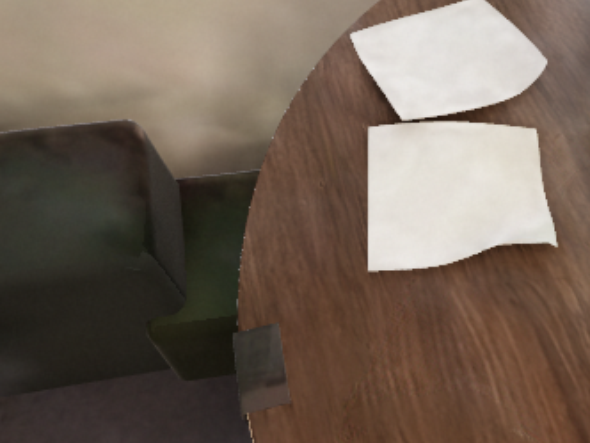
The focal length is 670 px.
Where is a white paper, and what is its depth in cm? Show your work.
Pixel: (489, 168)
Edges: (368, 196), (545, 196)
Span in the image = 545 - 368 = 177 px
True span ≈ 12.2 cm
Distance from the camera = focal length × true span / span in the image = 670 × 12.2 / 177 = 46.2 cm
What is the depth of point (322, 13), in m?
1.18
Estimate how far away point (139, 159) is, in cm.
91.9
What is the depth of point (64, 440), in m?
1.03
